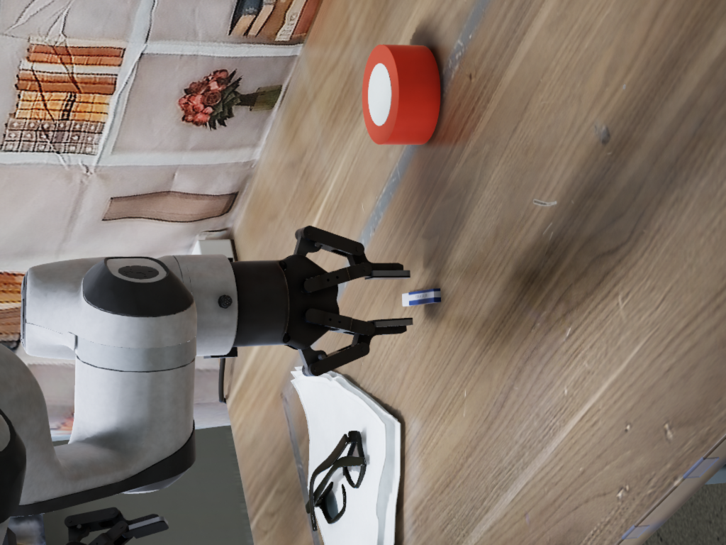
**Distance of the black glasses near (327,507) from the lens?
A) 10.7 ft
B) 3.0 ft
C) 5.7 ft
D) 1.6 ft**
C

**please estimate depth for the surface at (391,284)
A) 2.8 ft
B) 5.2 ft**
B

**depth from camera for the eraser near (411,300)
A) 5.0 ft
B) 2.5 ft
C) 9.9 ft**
A

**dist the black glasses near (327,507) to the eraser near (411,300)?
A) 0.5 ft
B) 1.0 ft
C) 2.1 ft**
B

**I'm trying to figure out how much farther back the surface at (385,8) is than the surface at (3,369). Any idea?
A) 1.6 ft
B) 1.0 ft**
A

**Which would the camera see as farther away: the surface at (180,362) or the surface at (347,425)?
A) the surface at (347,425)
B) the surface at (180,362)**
A

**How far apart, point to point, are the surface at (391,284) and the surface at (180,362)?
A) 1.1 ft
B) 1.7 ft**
A

